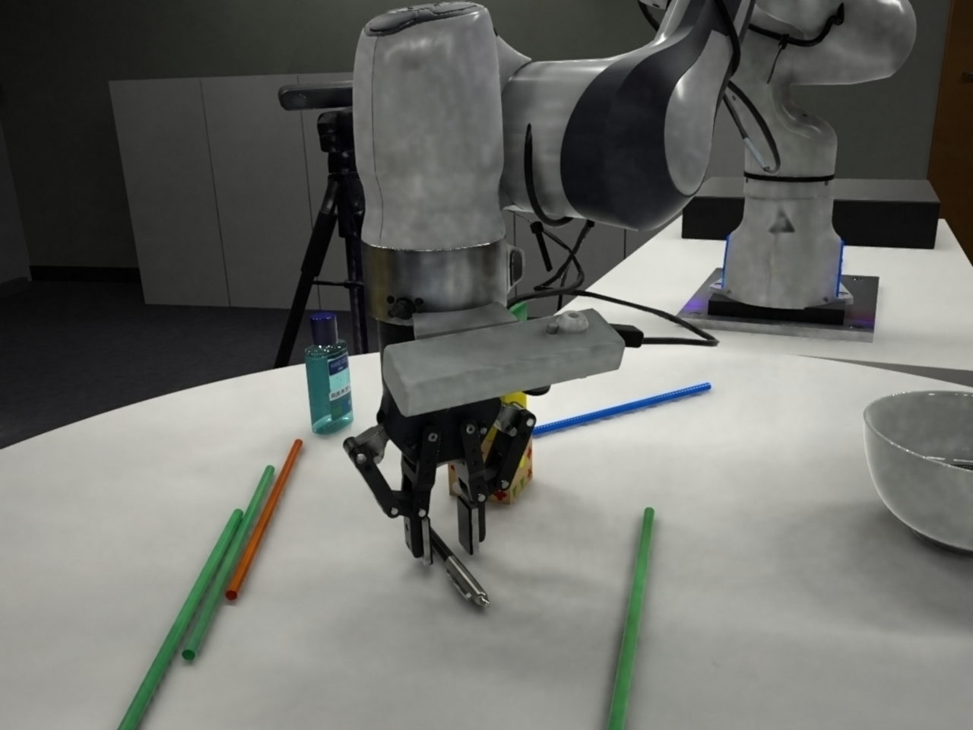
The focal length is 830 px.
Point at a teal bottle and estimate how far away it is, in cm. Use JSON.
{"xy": [336, 406], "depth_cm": 80.1}
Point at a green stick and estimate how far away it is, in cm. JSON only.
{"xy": [620, 693], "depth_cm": 44.5}
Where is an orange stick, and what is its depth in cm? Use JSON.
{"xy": [269, 510], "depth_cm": 65.1}
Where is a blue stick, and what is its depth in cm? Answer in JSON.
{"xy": [680, 393], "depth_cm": 86.9}
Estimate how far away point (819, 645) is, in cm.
49.1
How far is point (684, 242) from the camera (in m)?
1.704
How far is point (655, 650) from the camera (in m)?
0.490
